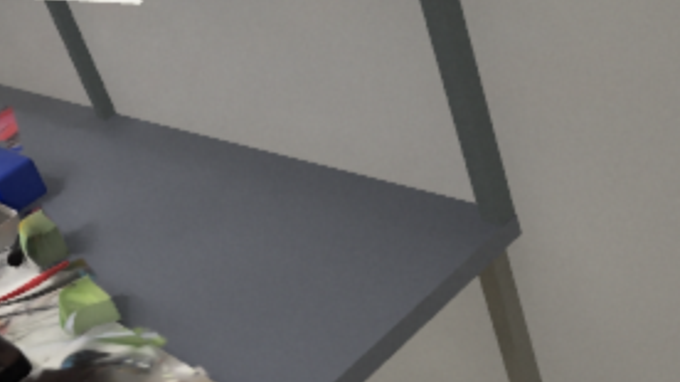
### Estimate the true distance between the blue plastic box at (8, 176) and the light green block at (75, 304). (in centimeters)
44.1

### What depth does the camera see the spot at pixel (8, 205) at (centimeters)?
150.8

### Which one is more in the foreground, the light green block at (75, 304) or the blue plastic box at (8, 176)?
light green block

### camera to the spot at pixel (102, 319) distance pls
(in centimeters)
115.2

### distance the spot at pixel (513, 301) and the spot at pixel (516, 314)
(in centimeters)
1.8

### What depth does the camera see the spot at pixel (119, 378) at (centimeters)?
105.2

